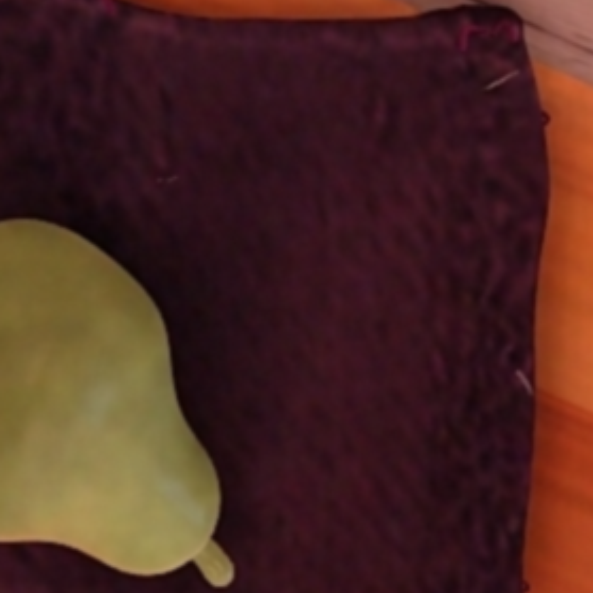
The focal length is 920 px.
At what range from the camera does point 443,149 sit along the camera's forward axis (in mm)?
138

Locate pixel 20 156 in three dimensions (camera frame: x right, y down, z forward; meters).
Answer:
(-0.040, -0.020, 0.128)

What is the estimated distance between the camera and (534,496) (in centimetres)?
15.8

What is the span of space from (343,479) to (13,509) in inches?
2.21

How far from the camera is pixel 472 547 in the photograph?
143 mm

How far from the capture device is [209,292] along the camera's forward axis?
0.441 ft

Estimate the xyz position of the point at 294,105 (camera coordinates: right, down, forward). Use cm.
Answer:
(-0.1, -2.8, 13.4)

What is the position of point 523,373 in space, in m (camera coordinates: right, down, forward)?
(0.032, 0.011, 0.141)

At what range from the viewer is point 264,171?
0.440 ft

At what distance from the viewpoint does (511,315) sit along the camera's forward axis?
0.140 m

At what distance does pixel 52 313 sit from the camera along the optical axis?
3.74 inches

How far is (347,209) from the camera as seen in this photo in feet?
0.447

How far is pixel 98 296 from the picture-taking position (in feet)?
0.327
